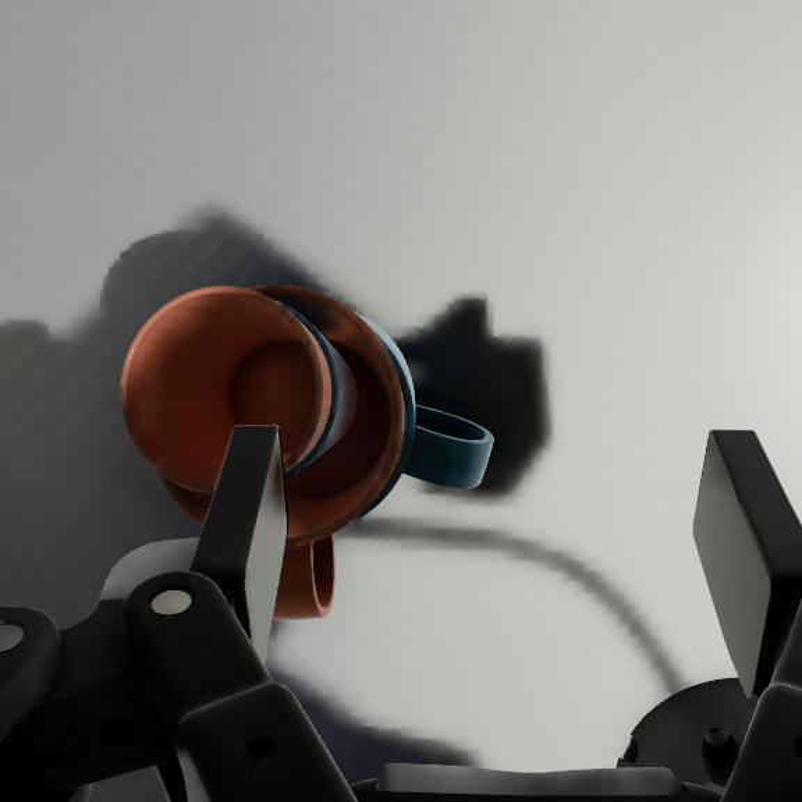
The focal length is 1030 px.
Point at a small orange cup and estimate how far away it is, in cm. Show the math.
Location: (167, 378)
Endpoints: (122, 415), (324, 356)
Span in the image = √((324 - 122)² + (415 - 356)²) = 210 px
Real span ≈ 4.2 cm
Depth = focal length × real span / span in the image = 1030 × 4.2 / 210 = 20.6 cm
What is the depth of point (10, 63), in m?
0.290
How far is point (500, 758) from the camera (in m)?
0.307
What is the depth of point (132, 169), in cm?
29.0
